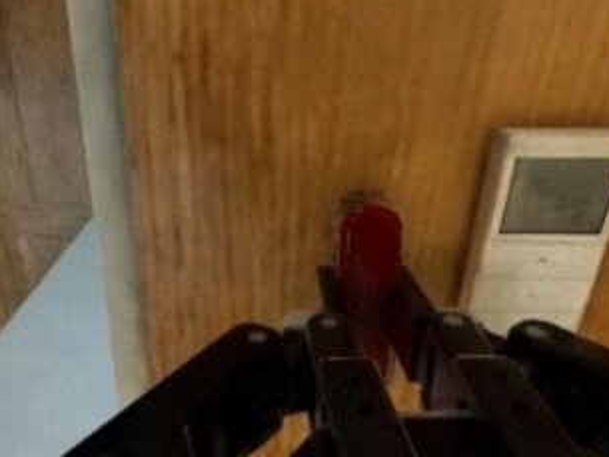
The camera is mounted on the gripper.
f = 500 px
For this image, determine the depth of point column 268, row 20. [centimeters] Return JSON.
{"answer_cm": 15.2}
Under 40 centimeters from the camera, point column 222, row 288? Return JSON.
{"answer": true}
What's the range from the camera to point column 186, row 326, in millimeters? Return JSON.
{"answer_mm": 195}
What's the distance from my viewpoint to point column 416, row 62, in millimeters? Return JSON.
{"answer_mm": 161}
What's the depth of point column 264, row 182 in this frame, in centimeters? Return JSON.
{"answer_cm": 17.3}
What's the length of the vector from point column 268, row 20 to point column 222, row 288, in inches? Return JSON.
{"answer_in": 3.8}
